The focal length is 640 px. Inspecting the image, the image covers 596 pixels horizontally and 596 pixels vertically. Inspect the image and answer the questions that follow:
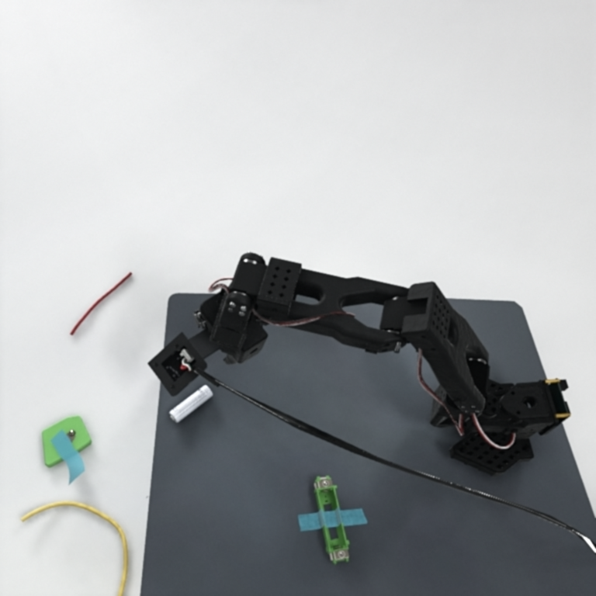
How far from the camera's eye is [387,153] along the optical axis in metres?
0.920

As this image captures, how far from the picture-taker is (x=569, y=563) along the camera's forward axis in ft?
2.157

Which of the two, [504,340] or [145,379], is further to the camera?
[504,340]

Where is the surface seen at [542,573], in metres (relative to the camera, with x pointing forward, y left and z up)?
(0.651, -0.248, -0.280)

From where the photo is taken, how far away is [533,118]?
979mm

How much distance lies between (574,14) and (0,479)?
1.138 m

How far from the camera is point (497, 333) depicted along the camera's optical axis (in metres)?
0.785

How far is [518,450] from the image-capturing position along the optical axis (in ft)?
2.246

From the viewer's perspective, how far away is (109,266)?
31.12 inches

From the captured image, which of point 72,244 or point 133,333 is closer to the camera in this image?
point 133,333

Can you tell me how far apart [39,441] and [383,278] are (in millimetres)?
443

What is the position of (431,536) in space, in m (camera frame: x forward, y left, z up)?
(0.660, -0.137, -0.246)

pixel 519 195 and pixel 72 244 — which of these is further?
pixel 519 195

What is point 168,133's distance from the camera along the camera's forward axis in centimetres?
90.5

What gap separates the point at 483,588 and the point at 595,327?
0.356m

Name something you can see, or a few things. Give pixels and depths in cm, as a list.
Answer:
- green block (58, 437): 67.3 cm
- white battery (181, 412): 69.0 cm
- blue tape strip (344, 518): 66.1 cm
- green battery holder (339, 551): 63.2 cm

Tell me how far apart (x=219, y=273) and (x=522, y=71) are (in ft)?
2.014

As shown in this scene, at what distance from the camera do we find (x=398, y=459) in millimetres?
697
